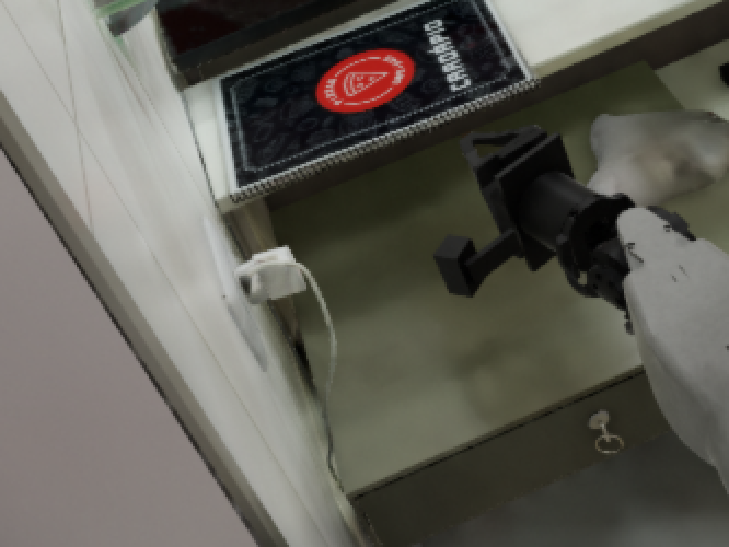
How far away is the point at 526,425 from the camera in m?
1.119

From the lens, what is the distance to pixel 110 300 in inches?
23.36

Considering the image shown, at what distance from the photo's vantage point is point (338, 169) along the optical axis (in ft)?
5.090

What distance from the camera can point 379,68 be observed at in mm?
1257

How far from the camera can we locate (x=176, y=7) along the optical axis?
137.2 cm

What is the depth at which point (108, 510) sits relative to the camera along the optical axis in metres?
0.677

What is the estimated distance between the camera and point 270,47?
1424 millimetres

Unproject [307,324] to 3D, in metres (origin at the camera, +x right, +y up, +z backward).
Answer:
(-0.055, -0.050, -1.288)

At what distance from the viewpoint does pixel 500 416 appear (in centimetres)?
112.2
